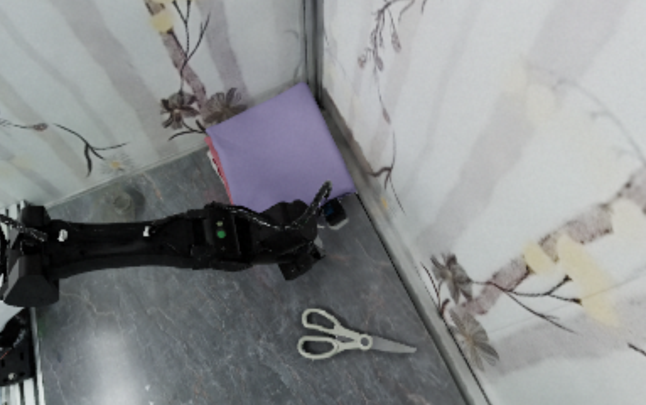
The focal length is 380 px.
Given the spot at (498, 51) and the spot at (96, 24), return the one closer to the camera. spot at (498, 51)
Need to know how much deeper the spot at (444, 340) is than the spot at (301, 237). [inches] 7.4
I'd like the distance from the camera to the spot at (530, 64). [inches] 15.5
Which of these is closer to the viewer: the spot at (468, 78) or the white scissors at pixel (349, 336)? spot at (468, 78)
